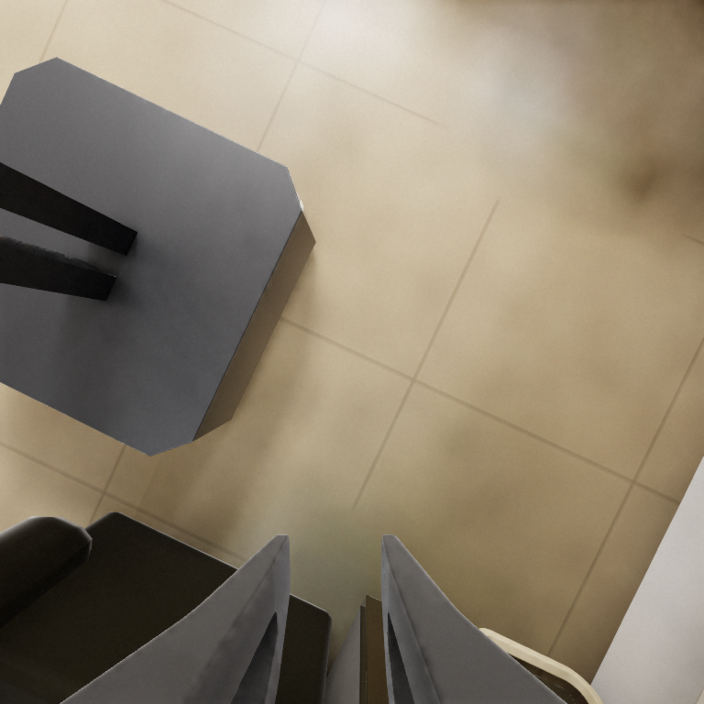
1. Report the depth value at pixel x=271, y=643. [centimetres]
The depth is 6.9 cm.
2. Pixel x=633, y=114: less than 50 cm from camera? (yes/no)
No.
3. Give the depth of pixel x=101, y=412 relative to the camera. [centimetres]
70.1 cm from the camera.
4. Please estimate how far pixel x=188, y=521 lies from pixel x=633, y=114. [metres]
I get 1.503 m.
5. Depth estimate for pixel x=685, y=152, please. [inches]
Depth: 35.3 in.
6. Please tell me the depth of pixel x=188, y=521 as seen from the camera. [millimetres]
The camera is 945 mm from pixel x=188, y=521.
